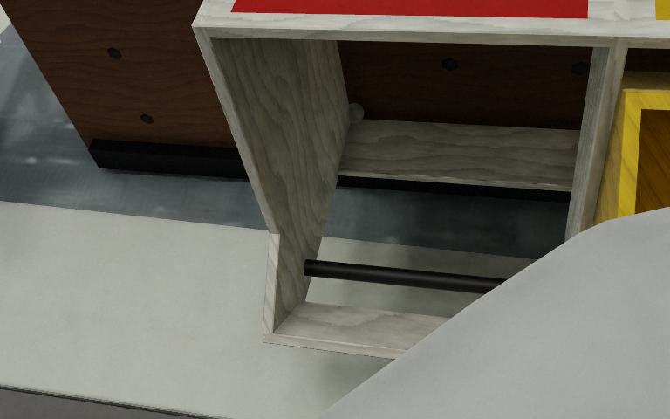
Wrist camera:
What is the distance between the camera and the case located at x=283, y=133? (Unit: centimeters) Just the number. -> 19.8
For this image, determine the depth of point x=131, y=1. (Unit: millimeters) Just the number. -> 253
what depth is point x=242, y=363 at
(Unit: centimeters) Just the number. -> 26.4
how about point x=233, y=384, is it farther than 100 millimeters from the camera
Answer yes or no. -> yes
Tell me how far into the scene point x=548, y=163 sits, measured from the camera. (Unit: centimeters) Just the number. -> 24.4
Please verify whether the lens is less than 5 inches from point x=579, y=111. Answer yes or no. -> no
